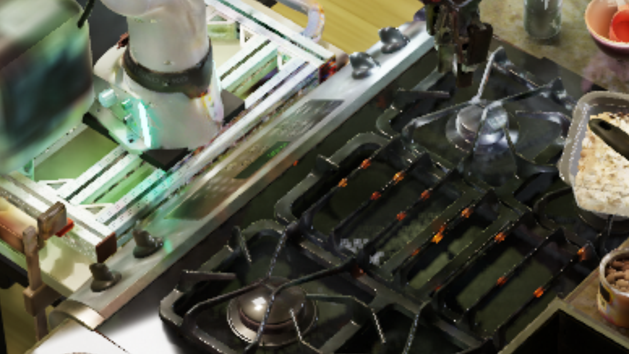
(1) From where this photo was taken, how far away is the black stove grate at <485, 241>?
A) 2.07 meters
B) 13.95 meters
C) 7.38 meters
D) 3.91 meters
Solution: D
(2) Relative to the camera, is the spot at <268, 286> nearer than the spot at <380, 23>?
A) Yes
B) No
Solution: A
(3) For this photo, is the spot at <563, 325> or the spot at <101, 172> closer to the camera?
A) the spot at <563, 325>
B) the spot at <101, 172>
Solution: A
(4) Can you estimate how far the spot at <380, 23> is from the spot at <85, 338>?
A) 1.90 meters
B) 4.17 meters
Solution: A
